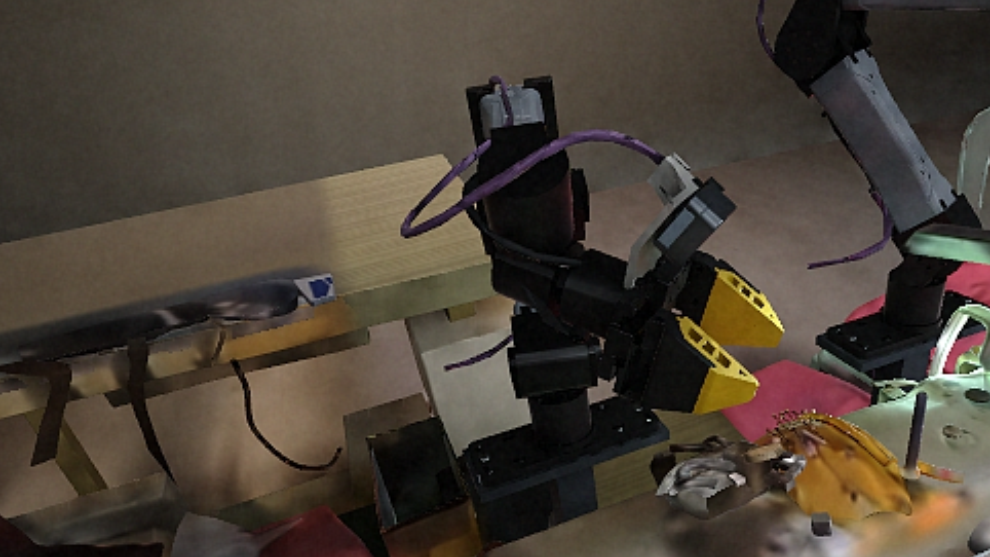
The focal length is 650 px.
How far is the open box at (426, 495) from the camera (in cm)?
86.2
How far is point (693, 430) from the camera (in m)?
1.24
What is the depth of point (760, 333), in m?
0.47
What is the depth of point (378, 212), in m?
1.30
